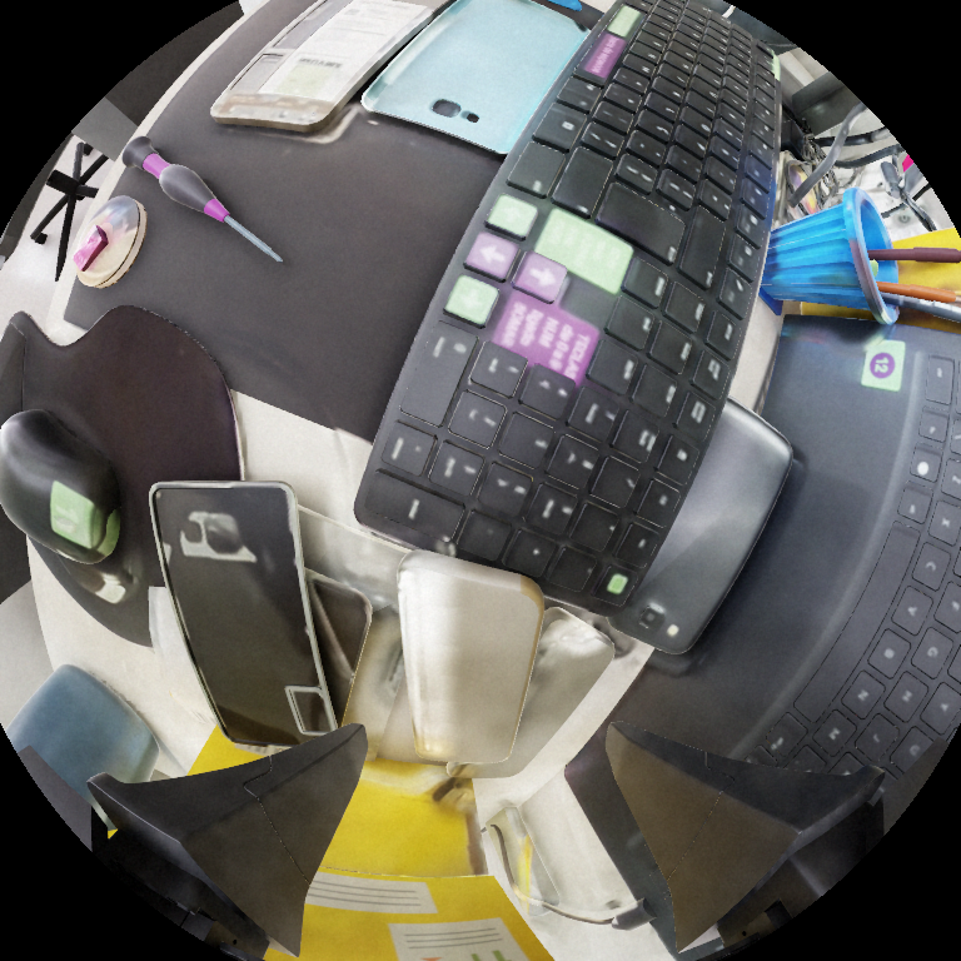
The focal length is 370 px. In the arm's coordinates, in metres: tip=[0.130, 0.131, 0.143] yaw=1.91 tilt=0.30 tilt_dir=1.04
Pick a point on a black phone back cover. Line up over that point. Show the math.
Black phone back cover: pixel (258, 666)
Where the gripper would land: (461, 638)
Error right in the picture: about -0.093 m
Error up in the picture: about -0.016 m
Picture right, in the arm's axes = (cos(yaw), sin(yaw)) = (cos(1.91), sin(1.91)) = (-0.333, 0.943)
Picture up, in the arm's axes = (-sin(yaw), cos(yaw)) = (-0.943, -0.333)
Move = error right * picture right + error up * picture up = -0.093 * (-0.333, 0.943) + (-0.016) * (-0.943, -0.333) = (0.046, -0.082) m
New position = tip + move = (0.130, 0.131) + (0.046, -0.082) = (0.176, 0.049) m
Distance to move = sqrt(0.046^2 + (-0.082)^2) = 0.094 m
Lined up before moving (within 0.02 m)? 0.094 >= 0.02, so no
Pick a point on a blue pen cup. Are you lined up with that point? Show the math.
Blue pen cup: pixel (813, 274)
Where the gripper would land: (461, 638)
Error right in the picture: about 0.176 m
Error up in the picture: about 0.167 m
Picture right, in the arm's axes = (cos(yaw), sin(yaw)) = (cos(1.91), sin(1.91)) = (-0.333, 0.943)
Picture up, in the arm's axes = (-sin(yaw), cos(yaw)) = (-0.943, -0.333)
Move = error right * picture right + error up * picture up = 0.176 * (-0.333, 0.943) + 0.167 * (-0.943, -0.333) = (-0.216, 0.110) m
New position = tip + move = (0.130, 0.131) + (-0.216, 0.110) = (-0.086, 0.241) m
Distance to move = sqrt((-0.216)^2 + 0.110^2) = 0.242 m
Lined up (within 0.02 m)? 0.242 >= 0.02, so no
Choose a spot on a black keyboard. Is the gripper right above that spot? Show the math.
Black keyboard: pixel (558, 299)
Where the gripper would land: (461, 638)
Error right in the picture: about 0.039 m
Error up in the picture: about 0.129 m
Picture right, in the arm's axes = (cos(yaw), sin(yaw)) = (cos(1.91), sin(1.91)) = (-0.333, 0.943)
Picture up, in the arm's axes = (-sin(yaw), cos(yaw)) = (-0.943, -0.333)
Move = error right * picture right + error up * picture up = 0.039 * (-0.333, 0.943) + 0.129 * (-0.943, -0.333) = (-0.135, -0.006) m
New position = tip + move = (0.130, 0.131) + (-0.135, -0.006) = (-0.005, 0.125) m
Distance to move = sqrt((-0.135)^2 + (-0.006)^2) = 0.135 m
Lined up (within 0.02 m)? 0.135 >= 0.02, so no
